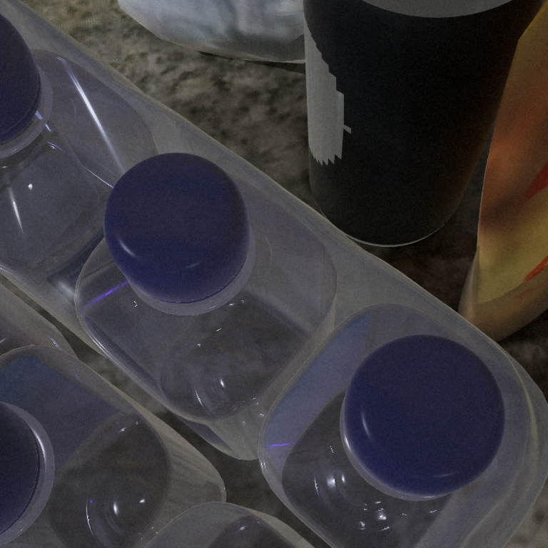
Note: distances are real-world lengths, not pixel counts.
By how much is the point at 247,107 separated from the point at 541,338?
0.564ft

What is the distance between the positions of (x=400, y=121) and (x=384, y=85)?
0.062 feet

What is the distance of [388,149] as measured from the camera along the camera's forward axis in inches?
10.00

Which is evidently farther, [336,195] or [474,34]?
[336,195]

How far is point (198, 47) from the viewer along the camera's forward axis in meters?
0.369

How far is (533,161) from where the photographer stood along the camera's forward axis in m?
0.195

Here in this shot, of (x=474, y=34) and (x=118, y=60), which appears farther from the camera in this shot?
(x=118, y=60)

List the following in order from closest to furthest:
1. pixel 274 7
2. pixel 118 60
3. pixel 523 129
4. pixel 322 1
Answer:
pixel 523 129 < pixel 322 1 < pixel 274 7 < pixel 118 60

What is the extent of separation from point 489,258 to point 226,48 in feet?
0.606

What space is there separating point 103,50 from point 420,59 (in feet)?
0.744

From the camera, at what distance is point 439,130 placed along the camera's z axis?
0.241 m

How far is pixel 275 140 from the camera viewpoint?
365mm

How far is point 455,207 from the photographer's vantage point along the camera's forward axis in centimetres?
32.9

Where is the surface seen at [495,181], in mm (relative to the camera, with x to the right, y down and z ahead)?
(54, -23, 187)

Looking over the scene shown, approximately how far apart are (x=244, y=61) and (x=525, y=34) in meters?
0.258

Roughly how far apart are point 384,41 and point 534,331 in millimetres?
174

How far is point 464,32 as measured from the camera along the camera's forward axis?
194 mm

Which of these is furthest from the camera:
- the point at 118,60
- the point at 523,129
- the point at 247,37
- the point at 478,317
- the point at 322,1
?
the point at 118,60

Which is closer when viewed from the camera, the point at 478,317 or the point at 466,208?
the point at 478,317

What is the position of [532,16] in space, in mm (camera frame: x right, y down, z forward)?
(70, -69, 207)

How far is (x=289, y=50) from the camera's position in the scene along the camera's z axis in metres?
0.337

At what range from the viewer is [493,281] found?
0.804 feet

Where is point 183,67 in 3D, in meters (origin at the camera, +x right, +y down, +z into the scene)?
(-0.045, -0.102, 0.380)
